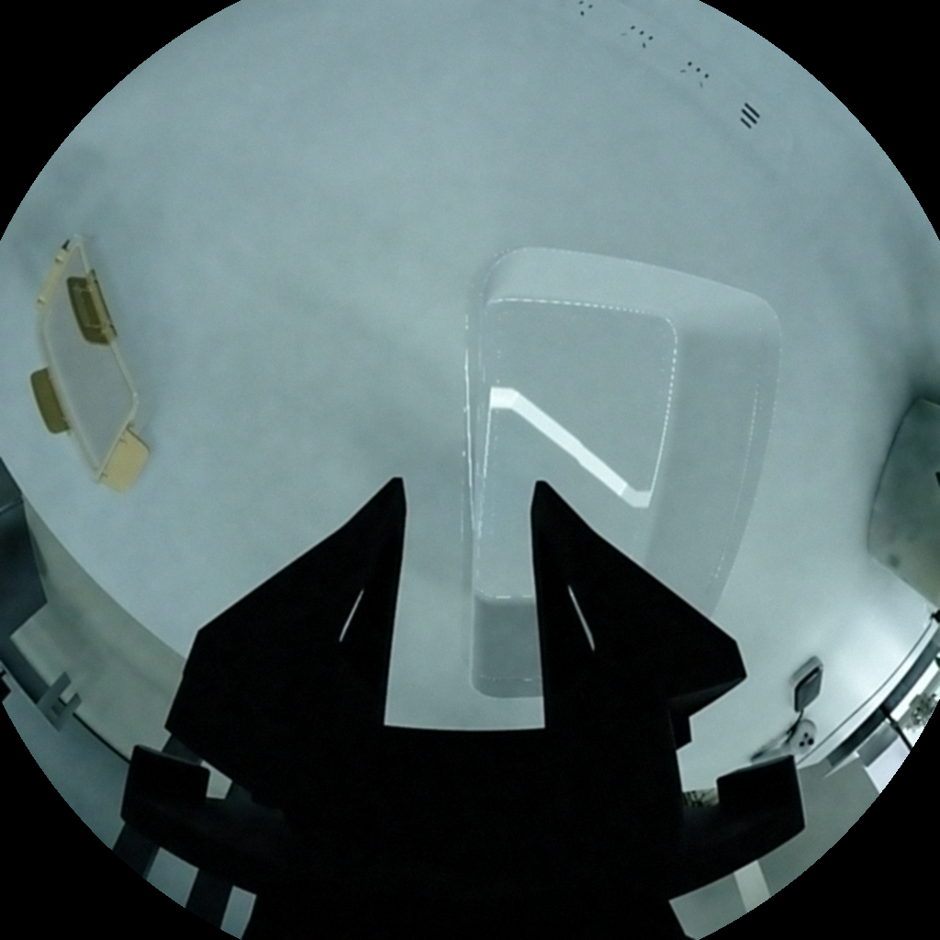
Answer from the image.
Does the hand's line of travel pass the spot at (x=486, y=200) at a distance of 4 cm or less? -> no
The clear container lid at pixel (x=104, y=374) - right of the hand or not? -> no
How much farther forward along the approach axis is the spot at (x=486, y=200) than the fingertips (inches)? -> 4.0 in
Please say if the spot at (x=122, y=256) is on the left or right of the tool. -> left
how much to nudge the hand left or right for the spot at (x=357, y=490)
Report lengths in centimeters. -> left 5.8 cm
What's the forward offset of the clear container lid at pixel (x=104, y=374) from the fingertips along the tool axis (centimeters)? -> 6.2 cm
